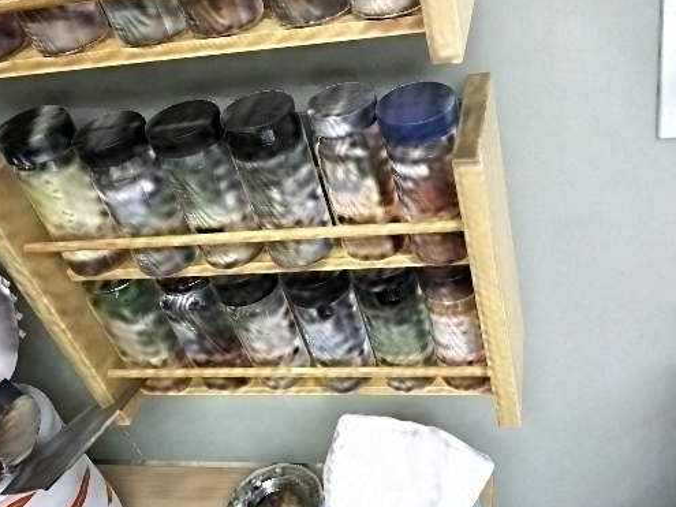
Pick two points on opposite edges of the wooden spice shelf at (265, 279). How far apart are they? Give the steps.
Actual size ≈ 33.0 cm
Endpoints: (34, 310), (513, 248)
Size in pixels = √((513 - 34)² + (310 - 248)²) = 483 px
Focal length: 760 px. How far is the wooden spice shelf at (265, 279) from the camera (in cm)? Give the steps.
Distance from the camera = focal length · actual size / size in pixels = 760 · 33.0 / 483 = 51.9 cm
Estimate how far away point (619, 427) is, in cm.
68.2
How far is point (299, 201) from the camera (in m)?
0.467
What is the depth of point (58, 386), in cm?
75.8
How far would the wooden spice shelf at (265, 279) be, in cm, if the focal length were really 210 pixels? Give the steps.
Distance from the camera = focal length · actual size / size in pixels = 210 · 33.0 / 483 = 14.3 cm
